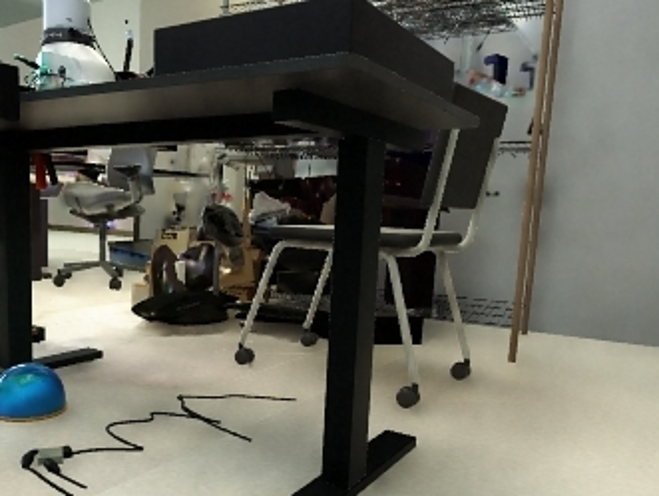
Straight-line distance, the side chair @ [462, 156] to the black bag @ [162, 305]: 4 feet.
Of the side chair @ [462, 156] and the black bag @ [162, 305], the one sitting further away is the black bag.
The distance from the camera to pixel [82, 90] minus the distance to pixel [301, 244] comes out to -3 feet.
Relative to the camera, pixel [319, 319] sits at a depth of 8 feet.
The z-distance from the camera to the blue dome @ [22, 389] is 4 feet.
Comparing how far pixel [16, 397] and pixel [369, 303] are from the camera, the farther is pixel [16, 397].
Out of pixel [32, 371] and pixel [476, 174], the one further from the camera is pixel [476, 174].
